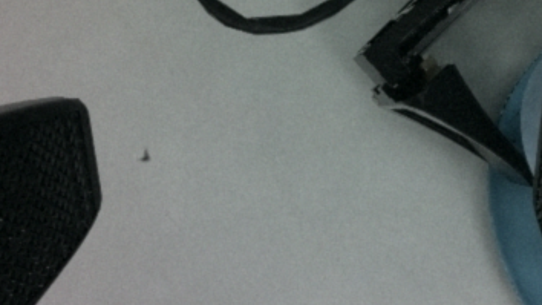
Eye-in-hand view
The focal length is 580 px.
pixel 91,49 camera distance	30 cm
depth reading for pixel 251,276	27 cm
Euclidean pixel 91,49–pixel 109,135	5 cm
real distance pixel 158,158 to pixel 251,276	7 cm
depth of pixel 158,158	29 cm
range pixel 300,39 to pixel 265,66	2 cm
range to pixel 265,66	29 cm
